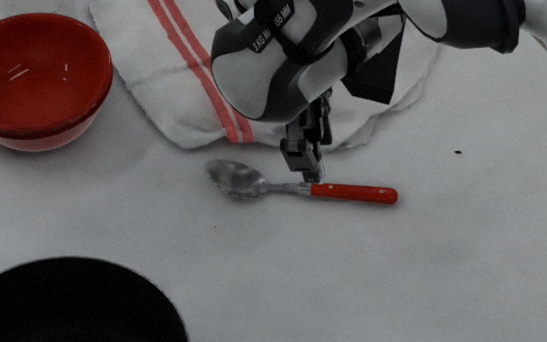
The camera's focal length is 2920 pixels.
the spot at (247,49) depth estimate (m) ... 2.46
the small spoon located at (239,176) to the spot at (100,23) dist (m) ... 0.26
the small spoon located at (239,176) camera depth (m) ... 2.91
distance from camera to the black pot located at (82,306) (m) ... 2.79
